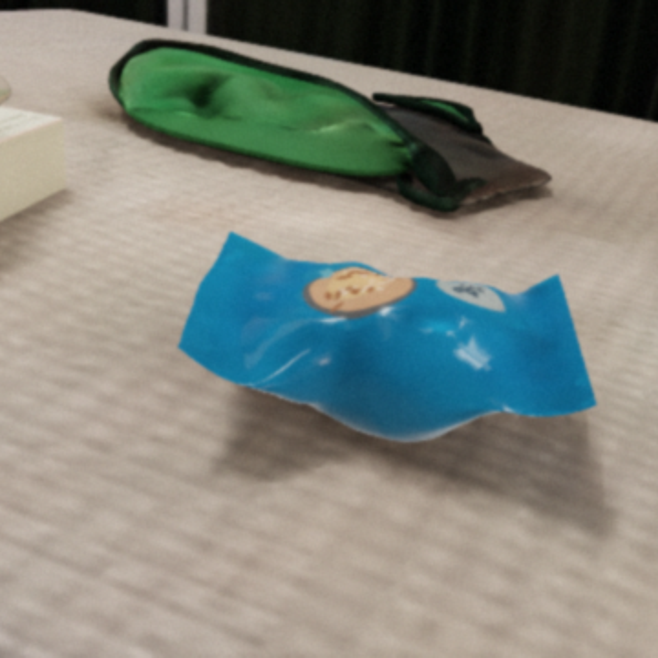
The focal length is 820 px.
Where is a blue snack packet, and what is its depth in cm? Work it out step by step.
Position in the image: (348, 331)
Edge pixels: (186, 320), (586, 372)
Size in the image = sqrt((586 - 186)^2 + (372 - 320)^2) = 403 px
Actual size: about 8.8 cm
Distance = focal length * actual size / size in the image = 820 * 8.8 / 403 = 17.9 cm
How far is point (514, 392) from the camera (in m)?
0.172
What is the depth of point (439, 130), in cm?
46.2
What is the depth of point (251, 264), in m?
0.215
